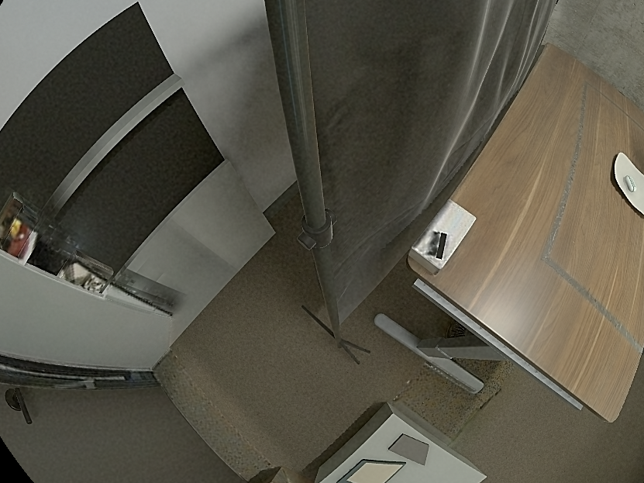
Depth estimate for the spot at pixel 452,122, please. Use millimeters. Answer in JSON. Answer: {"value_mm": 365}
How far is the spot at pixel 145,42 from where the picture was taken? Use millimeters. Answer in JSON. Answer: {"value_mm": 484}
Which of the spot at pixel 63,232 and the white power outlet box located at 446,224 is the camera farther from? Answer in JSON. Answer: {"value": "spot at pixel 63,232"}
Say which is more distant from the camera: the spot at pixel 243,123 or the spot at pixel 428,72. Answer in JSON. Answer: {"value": "spot at pixel 243,123"}
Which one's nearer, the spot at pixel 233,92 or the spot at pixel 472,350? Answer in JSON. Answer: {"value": "spot at pixel 472,350"}
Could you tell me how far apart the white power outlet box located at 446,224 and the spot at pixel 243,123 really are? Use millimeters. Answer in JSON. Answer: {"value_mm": 855}
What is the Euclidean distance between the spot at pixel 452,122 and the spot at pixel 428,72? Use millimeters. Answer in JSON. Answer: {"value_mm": 161}
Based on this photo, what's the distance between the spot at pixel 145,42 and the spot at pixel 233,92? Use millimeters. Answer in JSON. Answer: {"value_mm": 405}
